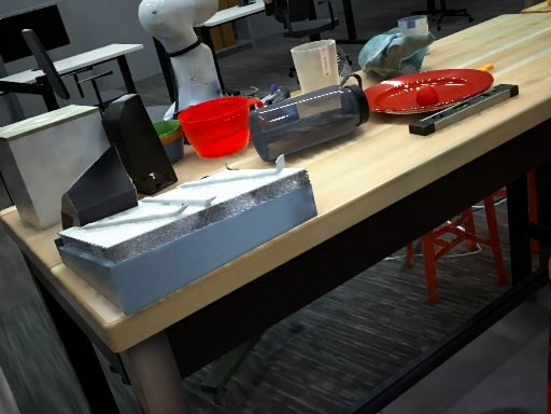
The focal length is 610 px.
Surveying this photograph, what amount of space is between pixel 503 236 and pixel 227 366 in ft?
4.353

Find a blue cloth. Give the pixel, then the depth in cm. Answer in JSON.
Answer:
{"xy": [382, 49], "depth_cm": 136.2}

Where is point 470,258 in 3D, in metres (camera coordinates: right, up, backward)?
(0.783, -0.205, -2.455)

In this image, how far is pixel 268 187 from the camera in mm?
761

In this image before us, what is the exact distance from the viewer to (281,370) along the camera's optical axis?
6.880ft

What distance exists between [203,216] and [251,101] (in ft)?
1.679

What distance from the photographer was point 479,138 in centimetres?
95.9

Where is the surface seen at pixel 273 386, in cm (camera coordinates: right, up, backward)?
(-0.5, -59.4, -203.1)

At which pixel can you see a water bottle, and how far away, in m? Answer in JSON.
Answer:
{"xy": [339, 112], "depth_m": 1.034}

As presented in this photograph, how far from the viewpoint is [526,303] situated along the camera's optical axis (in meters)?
2.119

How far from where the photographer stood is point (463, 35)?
5.505 feet

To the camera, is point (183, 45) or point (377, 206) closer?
point (377, 206)

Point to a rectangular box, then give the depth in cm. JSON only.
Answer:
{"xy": [139, 280], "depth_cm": 67.5}

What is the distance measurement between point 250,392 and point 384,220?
1.309 metres

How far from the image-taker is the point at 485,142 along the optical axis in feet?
3.184

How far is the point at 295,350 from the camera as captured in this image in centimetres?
217.5

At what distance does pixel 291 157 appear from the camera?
1.048 metres

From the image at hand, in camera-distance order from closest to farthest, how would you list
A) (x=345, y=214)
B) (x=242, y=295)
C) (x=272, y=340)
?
(x=242, y=295)
(x=345, y=214)
(x=272, y=340)

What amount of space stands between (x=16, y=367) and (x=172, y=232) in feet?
6.982

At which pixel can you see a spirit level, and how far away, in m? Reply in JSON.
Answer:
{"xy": [457, 109], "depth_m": 1.036}

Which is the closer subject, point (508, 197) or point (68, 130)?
point (68, 130)

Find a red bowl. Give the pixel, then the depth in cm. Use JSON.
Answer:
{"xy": [207, 134], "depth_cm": 110.4}
